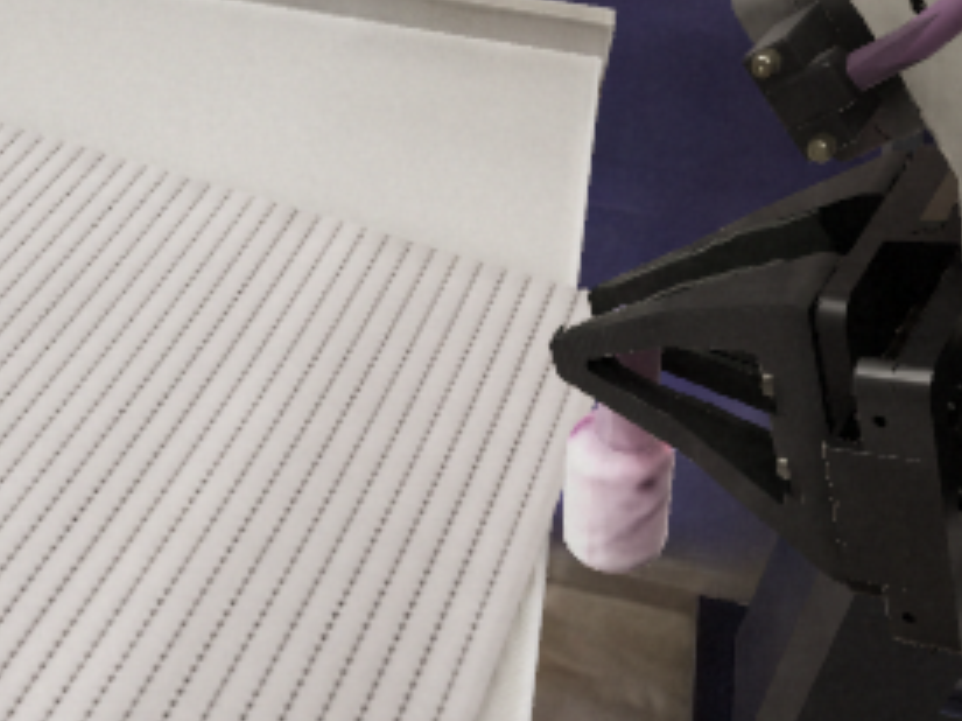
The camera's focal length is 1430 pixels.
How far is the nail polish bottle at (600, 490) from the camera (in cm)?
35.4
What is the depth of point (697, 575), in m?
1.357
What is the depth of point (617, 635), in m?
1.326
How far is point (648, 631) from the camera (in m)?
1.331
